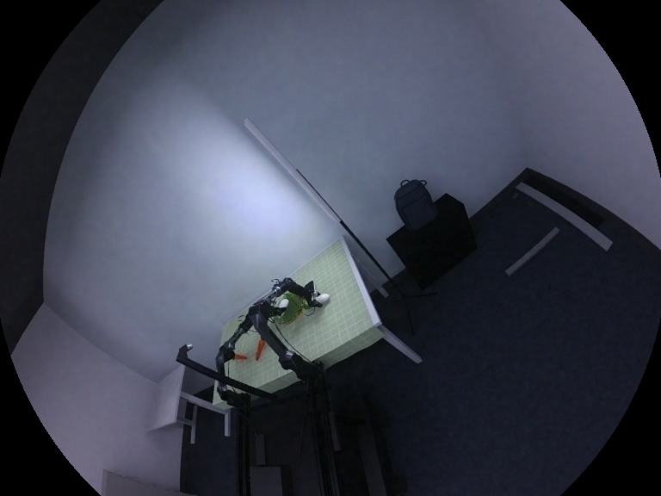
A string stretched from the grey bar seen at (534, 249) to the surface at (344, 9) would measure 7 feet.
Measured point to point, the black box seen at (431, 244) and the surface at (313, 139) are 3 feet apart.
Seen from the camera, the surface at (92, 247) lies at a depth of 4 feet.
